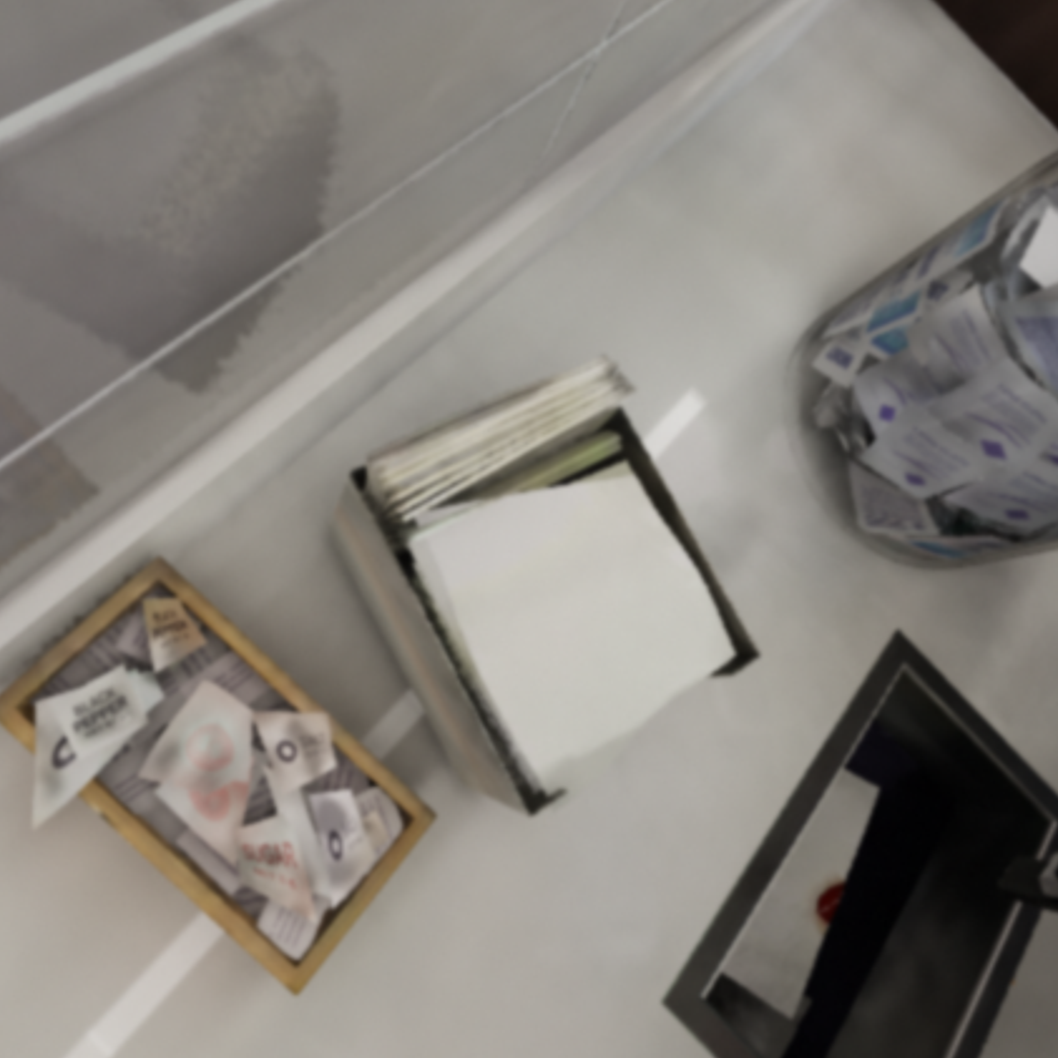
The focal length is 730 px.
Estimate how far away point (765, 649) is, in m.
0.481
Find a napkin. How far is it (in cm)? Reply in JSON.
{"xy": [604, 566], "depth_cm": 34.5}
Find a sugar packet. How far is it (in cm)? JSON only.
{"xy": [275, 843], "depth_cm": 31.7}
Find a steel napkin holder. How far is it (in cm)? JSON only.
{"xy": [453, 704], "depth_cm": 33.5}
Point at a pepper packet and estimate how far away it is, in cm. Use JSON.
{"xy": [86, 719], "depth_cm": 30.8}
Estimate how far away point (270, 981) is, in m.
0.357
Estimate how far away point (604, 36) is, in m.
0.297
